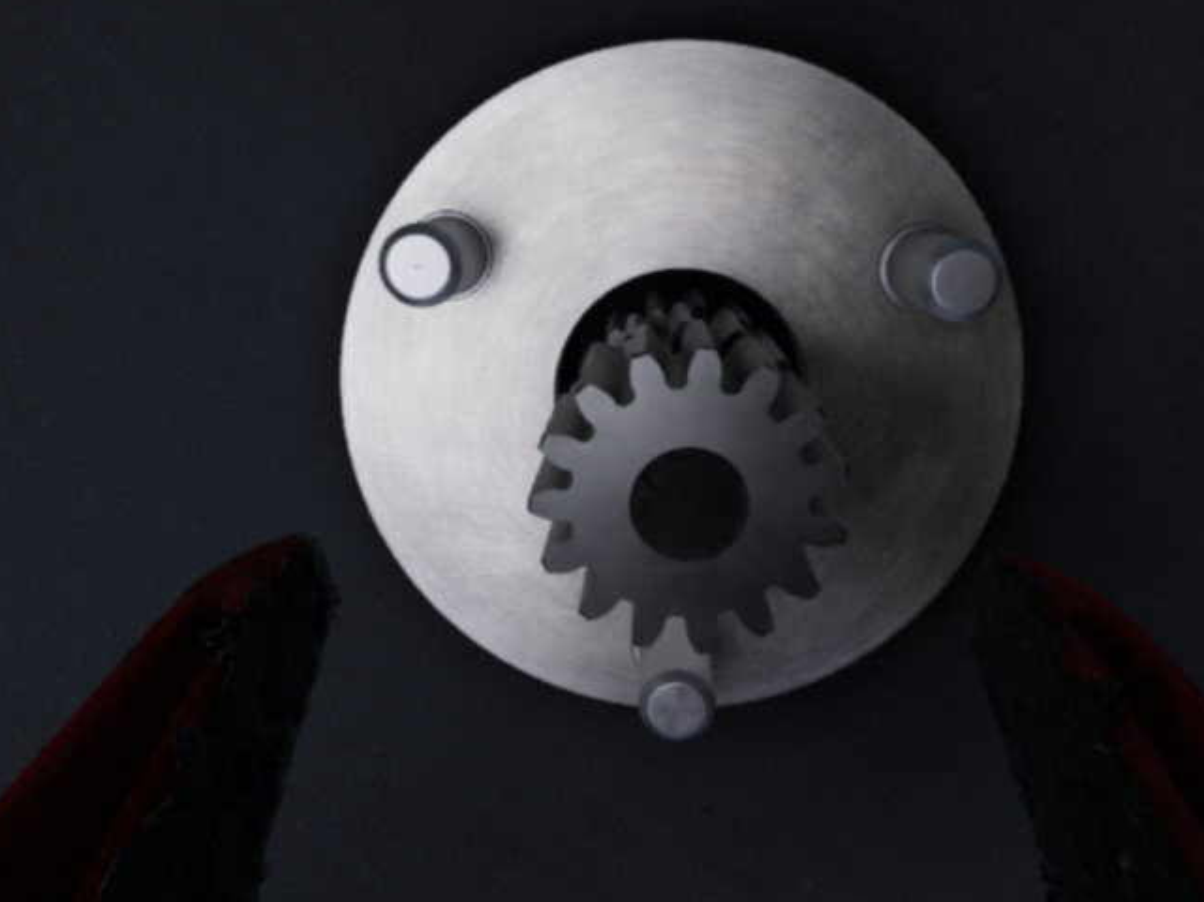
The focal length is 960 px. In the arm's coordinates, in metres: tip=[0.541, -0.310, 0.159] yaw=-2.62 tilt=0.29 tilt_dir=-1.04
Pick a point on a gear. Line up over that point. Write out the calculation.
Gear: pixel (767, 495)
Where the gripper would land: (653, 377)
Gap right in the picture ≈ 0.015 m
Gap up in the picture ≈ 0.000 m
Picture right, in the arm's axes = (cos(yaw), sin(yaw)) = (cos(-2.62), sin(-2.62)) = (-0.867, -0.498)
Picture up, in the arm's axes = (-sin(yaw), cos(yaw)) = (0.498, -0.867)
Move = gap right * picture right + gap up * picture up = 0.015 * (-0.867, -0.498) + 0.000 * (0.498, -0.867) = (-0.013, -0.007) m
Target = tip + move = (0.541, -0.310) + (-0.013, -0.007) = (0.528, -0.317) m
Length of the move = sqrt((-0.013)^2 + (-0.007)^2) = 0.015 m
Already lined up (within 0.02 m)? 0.015 < 0.02, so yes
